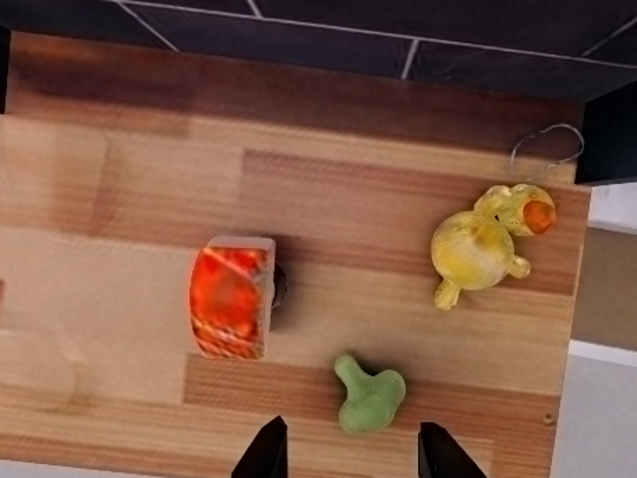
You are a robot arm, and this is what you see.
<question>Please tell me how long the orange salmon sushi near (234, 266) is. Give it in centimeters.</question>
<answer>5.6 cm</answer>
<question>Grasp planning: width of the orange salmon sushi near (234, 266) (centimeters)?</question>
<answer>3.4 cm</answer>
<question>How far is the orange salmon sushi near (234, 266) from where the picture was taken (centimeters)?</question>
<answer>14.1 cm</answer>
